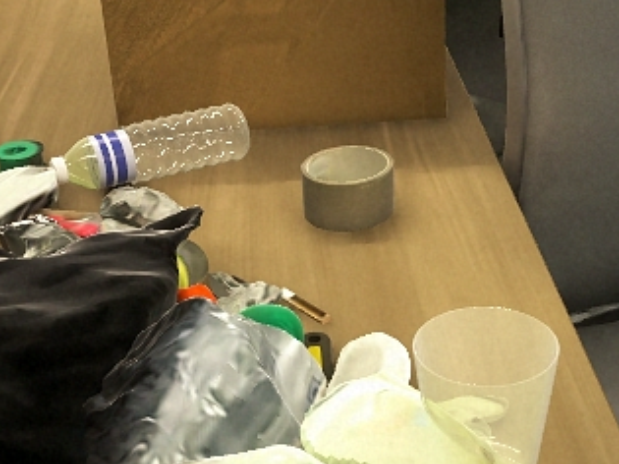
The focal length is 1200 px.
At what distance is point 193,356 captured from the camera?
2.447 ft

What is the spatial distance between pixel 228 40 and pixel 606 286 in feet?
1.600

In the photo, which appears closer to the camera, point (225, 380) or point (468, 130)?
point (225, 380)

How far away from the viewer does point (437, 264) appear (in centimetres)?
102.5

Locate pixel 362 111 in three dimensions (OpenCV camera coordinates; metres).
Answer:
(0.058, -0.132, 1.305)

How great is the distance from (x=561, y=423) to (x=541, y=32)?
0.453 m

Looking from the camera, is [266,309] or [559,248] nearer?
[266,309]

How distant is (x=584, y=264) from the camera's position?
4.114ft

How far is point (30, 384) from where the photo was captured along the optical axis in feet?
2.413

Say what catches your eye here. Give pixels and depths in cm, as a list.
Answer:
- grey duct tape roll (354, 189): 106.7 cm
- clear plastic bottle (116, 152): 116.1 cm
- cup (480, 354): 77.1 cm

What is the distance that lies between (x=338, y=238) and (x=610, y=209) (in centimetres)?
31.3

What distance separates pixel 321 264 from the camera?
103.6 centimetres

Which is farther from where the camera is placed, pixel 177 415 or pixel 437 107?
pixel 437 107

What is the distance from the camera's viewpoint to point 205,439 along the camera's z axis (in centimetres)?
71.9

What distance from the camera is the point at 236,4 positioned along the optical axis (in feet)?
4.078

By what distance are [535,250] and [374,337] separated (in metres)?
0.230

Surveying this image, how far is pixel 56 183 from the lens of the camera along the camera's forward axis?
1.158 meters

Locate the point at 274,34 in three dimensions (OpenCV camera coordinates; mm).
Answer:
(-37, -208, 1260)
